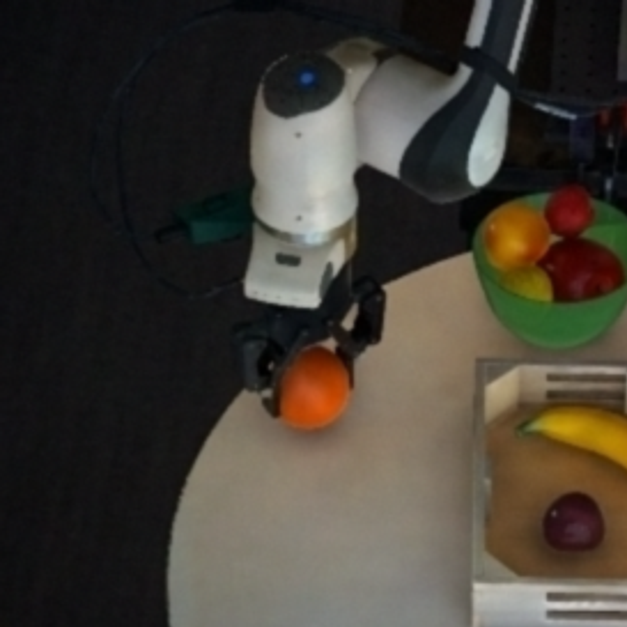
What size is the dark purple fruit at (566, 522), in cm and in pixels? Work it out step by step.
Actual size ≈ 5.5 cm
Edge pixels: (540, 522), (605, 522)
Size in the image = 605 - 540 = 65 px
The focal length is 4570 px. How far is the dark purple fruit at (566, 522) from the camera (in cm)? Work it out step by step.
Distance = focal length · actual size / size in the image = 4570 · 5.5 / 65 = 386.7 cm
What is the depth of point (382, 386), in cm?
402.7
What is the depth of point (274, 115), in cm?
373.2
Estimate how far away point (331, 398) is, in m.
3.94
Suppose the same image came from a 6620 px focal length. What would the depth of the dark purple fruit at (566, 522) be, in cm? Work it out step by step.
Distance = focal length · actual size / size in the image = 6620 · 5.5 / 65 = 560.2 cm
